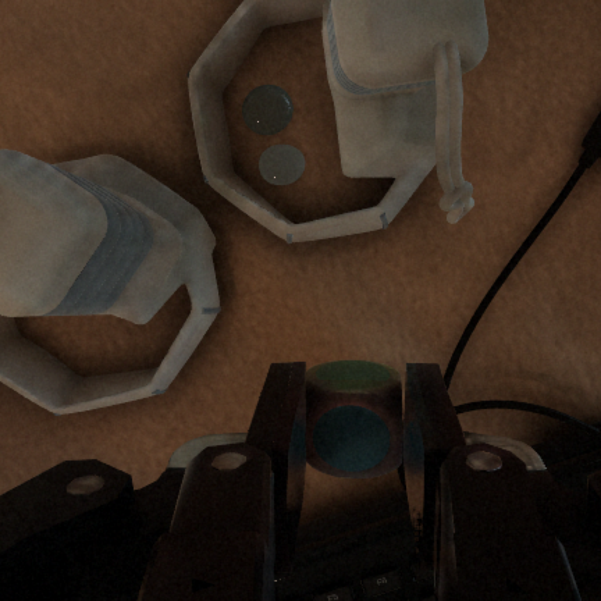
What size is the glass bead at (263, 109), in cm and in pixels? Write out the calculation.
Actual size ≈ 2.0 cm
Edge pixels: (242, 109), (293, 109)
Size in the image = 293 - 242 = 51 px
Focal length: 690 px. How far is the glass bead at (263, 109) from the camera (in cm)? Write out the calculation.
Depth = focal length · actual size / size in the image = 690 · 2.0 / 51 = 27.1 cm
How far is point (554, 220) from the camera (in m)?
0.28
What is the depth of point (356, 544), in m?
0.26
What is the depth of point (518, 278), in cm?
28.2
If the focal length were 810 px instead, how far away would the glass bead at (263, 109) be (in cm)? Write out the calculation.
Depth = focal length · actual size / size in the image = 810 · 2.0 / 51 = 31.8 cm
